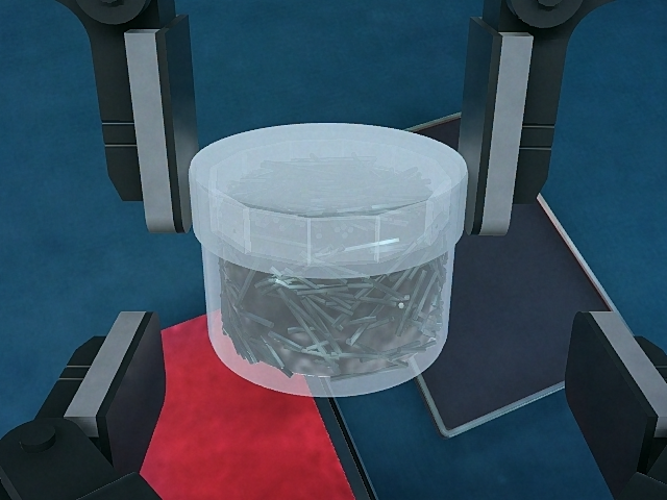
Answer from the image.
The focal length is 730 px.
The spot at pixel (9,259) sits 28.3 centimeters from the camera.
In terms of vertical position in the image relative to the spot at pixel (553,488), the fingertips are further up.
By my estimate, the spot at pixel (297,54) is 33.7 centimeters from the camera.
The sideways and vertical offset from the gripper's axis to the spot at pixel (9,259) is 13.2 centimeters to the left and 3.8 centimeters down.
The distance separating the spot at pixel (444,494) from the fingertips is 10.7 centimeters.
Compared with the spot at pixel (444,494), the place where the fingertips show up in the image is higher.
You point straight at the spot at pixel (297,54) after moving 2.3 centimeters to the left and 2.6 centimeters up.
